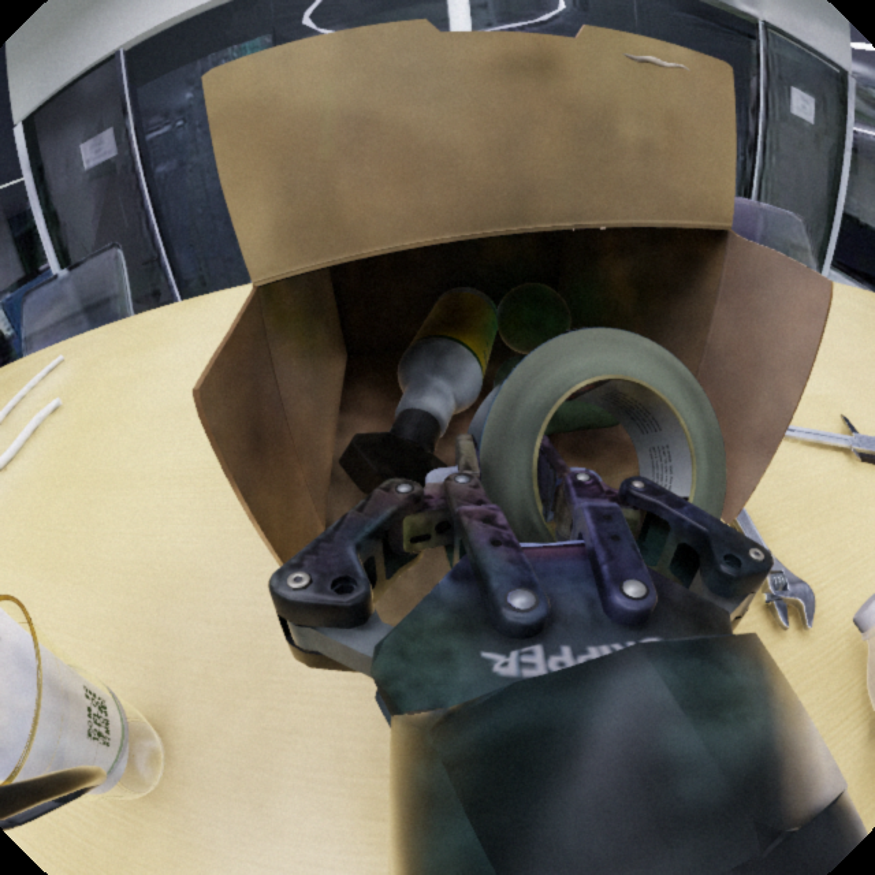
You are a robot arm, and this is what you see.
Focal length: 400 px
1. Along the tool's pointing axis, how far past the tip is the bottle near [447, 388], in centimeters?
The bottle near [447, 388]: 10.7 centimeters.
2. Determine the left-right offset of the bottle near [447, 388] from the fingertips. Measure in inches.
Estimate: 0.7 inches left.
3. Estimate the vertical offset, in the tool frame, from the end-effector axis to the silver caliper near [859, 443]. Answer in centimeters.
The gripper should go 2.5 centimeters down.
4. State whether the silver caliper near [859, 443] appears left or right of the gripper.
Going by the photo, right.
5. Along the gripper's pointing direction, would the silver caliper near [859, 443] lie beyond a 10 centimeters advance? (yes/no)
No.
